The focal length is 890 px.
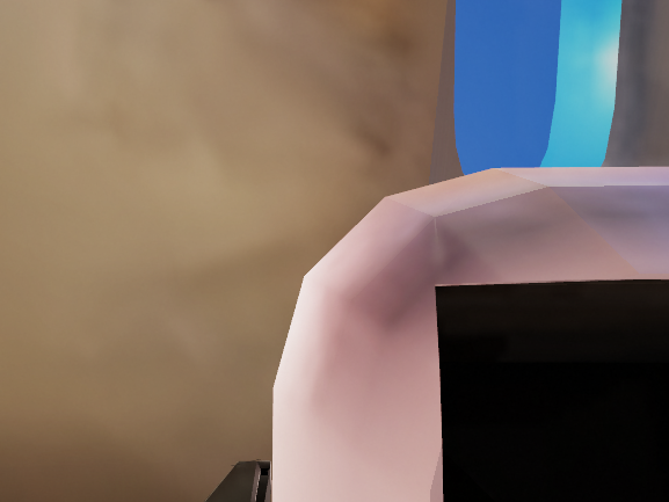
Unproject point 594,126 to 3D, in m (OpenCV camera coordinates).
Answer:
(0.077, -0.037, 0.263)

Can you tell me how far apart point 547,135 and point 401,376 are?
182 millimetres

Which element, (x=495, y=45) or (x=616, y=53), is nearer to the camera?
(x=616, y=53)

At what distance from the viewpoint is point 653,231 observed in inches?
4.10

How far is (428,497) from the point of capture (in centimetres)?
9.6

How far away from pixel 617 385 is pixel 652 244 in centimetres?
12.1

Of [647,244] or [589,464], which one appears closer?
[647,244]

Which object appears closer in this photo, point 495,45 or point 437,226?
point 437,226

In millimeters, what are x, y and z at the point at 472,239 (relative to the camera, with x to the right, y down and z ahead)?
(16, -1, 106)

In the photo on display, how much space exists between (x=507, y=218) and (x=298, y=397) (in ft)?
0.110

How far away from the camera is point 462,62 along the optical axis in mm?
356

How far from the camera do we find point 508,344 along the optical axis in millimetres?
174

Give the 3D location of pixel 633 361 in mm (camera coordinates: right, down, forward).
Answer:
(71, 26, 212)

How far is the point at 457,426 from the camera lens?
0.699 feet

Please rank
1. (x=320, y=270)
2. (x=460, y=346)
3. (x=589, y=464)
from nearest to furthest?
(x=320, y=270) → (x=460, y=346) → (x=589, y=464)

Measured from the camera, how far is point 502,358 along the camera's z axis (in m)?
0.206

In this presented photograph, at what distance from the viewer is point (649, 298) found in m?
0.115

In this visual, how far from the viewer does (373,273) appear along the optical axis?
108 millimetres

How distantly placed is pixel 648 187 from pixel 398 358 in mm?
38

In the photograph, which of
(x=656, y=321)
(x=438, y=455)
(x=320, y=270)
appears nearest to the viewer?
(x=438, y=455)

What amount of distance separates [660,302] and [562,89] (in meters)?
0.154

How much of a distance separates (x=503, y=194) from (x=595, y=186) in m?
0.011

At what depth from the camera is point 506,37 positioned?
30.5 cm
